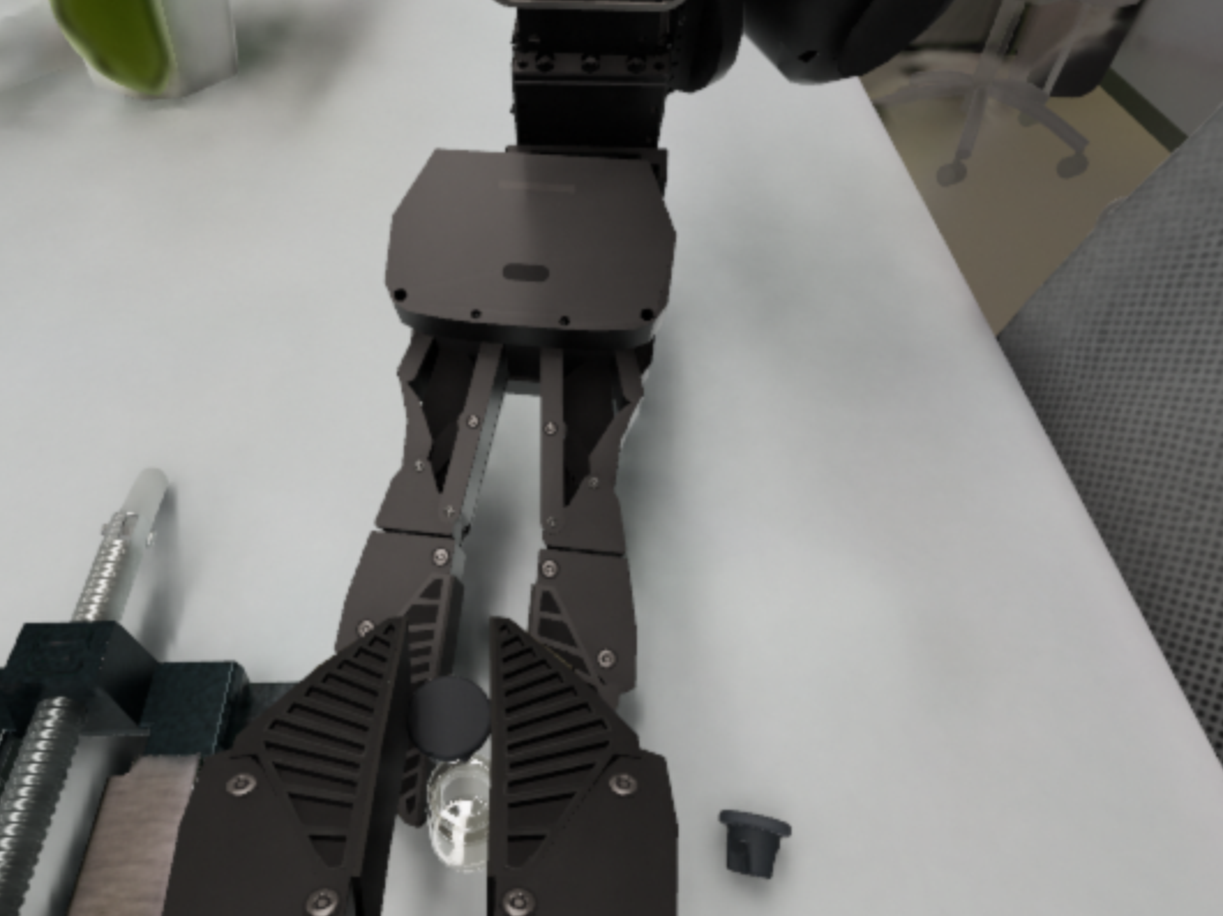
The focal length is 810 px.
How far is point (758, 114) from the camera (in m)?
0.569
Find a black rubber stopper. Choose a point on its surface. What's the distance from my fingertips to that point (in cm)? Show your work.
Where the fingertips would meet: pixel (449, 672), depth ≈ 17.7 cm
Black rubber stopper: pixel (464, 704), depth ≈ 17.4 cm
Forward = object depth − fingertip depth = 17.4 − 17.7 = -0.3 cm
Right of the fingertips ≈ 0.3 cm
Down from the fingertips ≈ 0.7 cm
Total distance = √(forward² + right² + down²) = √((-0.3)² + 0.3² + 0.7²) = 0.8 cm
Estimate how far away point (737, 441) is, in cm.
33.7
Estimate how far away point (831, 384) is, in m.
0.363
